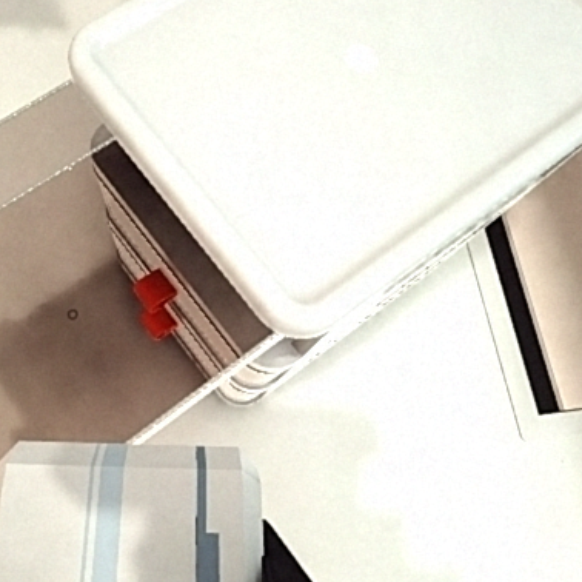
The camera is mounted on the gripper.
The distance from the camera to the spot at pixel <362, 56> is 19.4 cm.
The range from the camera to the small drawer cabinet at <345, 139> is 18.1 cm.
The z-distance from the camera to the spot at pixel <474, 251> is 36.0 cm.
